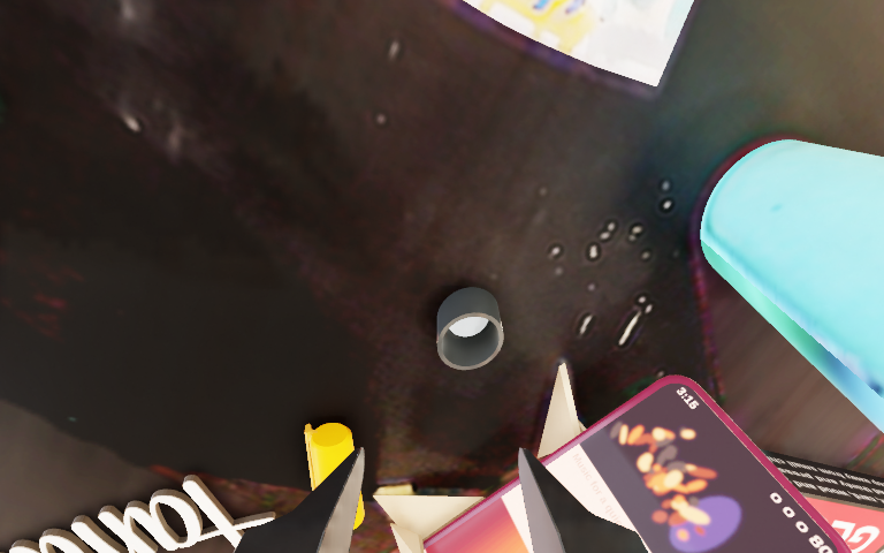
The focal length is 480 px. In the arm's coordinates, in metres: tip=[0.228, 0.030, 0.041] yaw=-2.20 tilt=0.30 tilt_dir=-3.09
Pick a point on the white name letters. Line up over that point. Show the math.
White name letters: pixel (190, 514)
Spot straight below the gripper: (402, 298)
Error right in the picture ≈ -0.090 m
Error up in the picture ≈ -0.088 m
Picture right, in the arm's axes = (cos(yaw), sin(yaw)) = (cos(-2.20), sin(-2.20)) = (-0.589, -0.808)
Picture up, in the arm's axes = (-sin(yaw), cos(yaw)) = (0.808, -0.589)
Move = error right * picture right + error up * picture up = -0.090 * (-0.589, -0.808) + (-0.088) * (0.808, -0.589) = (-0.018, 0.125) m
New position = tip + move = (0.228, 0.030) + (-0.018, 0.125) = (0.210, 0.155) m
Length of the move = sqrt((-0.018)^2 + 0.125^2) = 0.126 m
Already lined up (within 0.02 m)? 0.126 >= 0.02, so no
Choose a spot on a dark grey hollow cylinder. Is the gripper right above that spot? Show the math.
Dark grey hollow cylinder: pixel (458, 316)
Spot straight below the gripper: (402, 298)
Error right in the picture ≈ 0.017 m
Error up in the picture ≈ 0.001 m
Picture right, in the arm's axes = (cos(yaw), sin(yaw)) = (cos(-2.20), sin(-2.20)) = (-0.589, -0.808)
Picture up, in the arm's axes = (-sin(yaw), cos(yaw)) = (0.808, -0.589)
Move = error right * picture right + error up * picture up = 0.017 * (-0.589, -0.808) + 0.001 * (0.808, -0.589) = (-0.009, -0.014) m
New position = tip + move = (0.228, 0.030) + (-0.009, -0.014) = (0.219, 0.016) m
Length of the move = sqrt((-0.009)^2 + (-0.014)^2) = 0.017 m
Lined up (within 0.02 m)? 0.017 < 0.02, so yes
